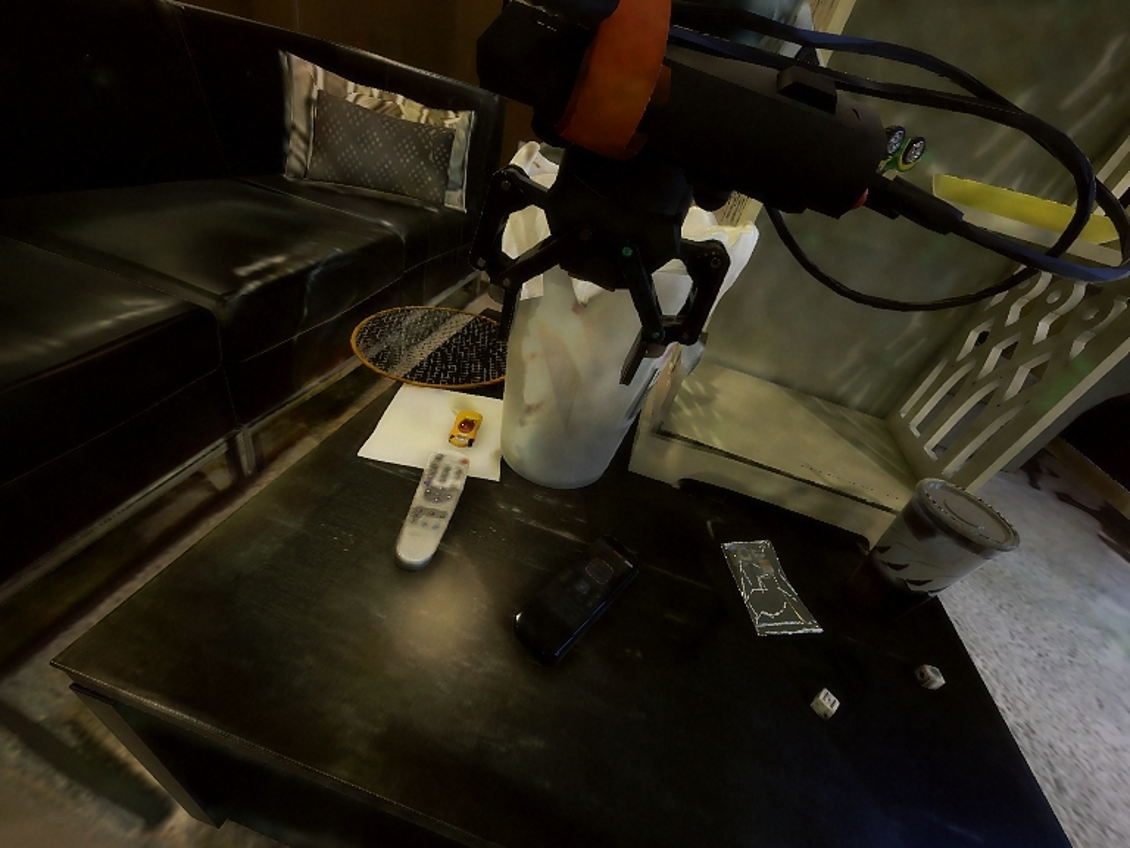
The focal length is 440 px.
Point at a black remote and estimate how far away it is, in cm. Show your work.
Pixel: (562, 598)
Edge pixels: (554, 577), (597, 619)
Span in the image = sqrt((597 - 554)^2 + (619 - 577)^2) = 60 px
Real span: about 5.5 cm
Depth = focal length * real span / span in the image = 440 * 5.5 / 60 = 40.3 cm
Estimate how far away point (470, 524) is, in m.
0.484
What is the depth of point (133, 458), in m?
0.680
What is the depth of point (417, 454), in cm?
54.7
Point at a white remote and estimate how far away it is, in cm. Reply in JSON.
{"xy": [449, 474], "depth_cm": 50.1}
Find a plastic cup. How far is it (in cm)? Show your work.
Pixel: (898, 576)
Edge pixels: (890, 622), (979, 498)
Span in the image = sqrt((979 - 890)^2 + (622 - 498)^2) = 153 px
Real span: about 16.7 cm
Depth = focal length * real span / span in the image = 440 * 16.7 / 153 = 48.0 cm
